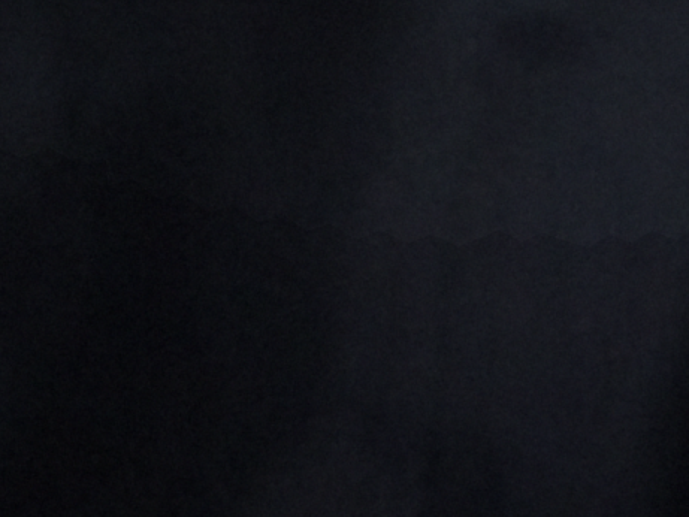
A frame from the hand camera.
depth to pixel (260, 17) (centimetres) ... 19.4
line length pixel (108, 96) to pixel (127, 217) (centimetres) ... 1.6
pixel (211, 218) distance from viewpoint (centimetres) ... 17.9
